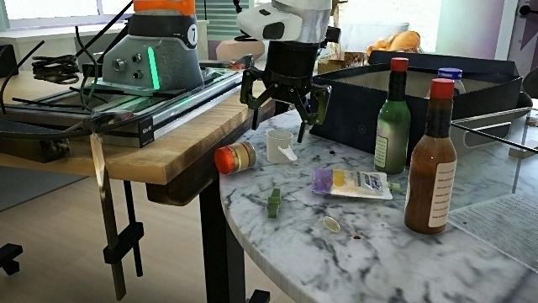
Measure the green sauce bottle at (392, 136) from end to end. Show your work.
True span ≈ 15.8 cm
Edge pixels: (389, 174), (398, 71)
Span in the image = √((398 − 389)² + (174 − 71)²) = 103 px
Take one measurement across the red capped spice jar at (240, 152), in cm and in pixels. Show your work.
True span ≈ 4.3 cm
Edge pixels: (237, 143), (245, 169)
Span in the image = √((245 − 237)² + (169 − 143)²) = 27 px
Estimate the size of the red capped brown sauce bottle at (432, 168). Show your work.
True span ≈ 15.9 cm
Edge pixels: (424, 234), (441, 98)
Span in the image = √((441 − 424)² + (234 − 98)²) = 137 px
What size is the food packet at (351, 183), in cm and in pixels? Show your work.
True span ≈ 12.5 cm
Edge pixels: (312, 181), (399, 186)
Span in the image = √((399 − 312)² + (186 − 181)²) = 87 px
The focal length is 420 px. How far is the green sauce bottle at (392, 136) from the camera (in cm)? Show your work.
Depth = focal length × true span ÷ span in the image = 420 × 15.8 ÷ 103 = 64.4 cm
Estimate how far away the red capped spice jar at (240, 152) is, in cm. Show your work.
Depth = focal length × true span ÷ span in the image = 420 × 4.3 ÷ 27 = 66.9 cm
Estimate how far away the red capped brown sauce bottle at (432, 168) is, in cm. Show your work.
Depth = focal length × true span ÷ span in the image = 420 × 15.9 ÷ 137 = 48.7 cm
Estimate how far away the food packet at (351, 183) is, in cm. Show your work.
Depth = focal length × true span ÷ span in the image = 420 × 12.5 ÷ 87 = 60.3 cm
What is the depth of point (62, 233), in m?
1.916
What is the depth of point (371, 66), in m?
0.946
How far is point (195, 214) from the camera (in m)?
2.075
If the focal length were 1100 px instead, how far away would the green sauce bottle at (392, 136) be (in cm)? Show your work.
Depth = focal length × true span ÷ span in the image = 1100 × 15.8 ÷ 103 = 168.7 cm
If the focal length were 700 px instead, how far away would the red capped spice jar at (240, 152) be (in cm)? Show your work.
Depth = focal length × true span ÷ span in the image = 700 × 4.3 ÷ 27 = 111.5 cm
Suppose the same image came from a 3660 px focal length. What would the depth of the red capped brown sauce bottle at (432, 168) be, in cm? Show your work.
Depth = focal length × true span ÷ span in the image = 3660 × 15.9 ÷ 137 = 424.8 cm
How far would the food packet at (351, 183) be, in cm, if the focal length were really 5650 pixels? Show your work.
Depth = focal length × true span ÷ span in the image = 5650 × 12.5 ÷ 87 = 811.8 cm
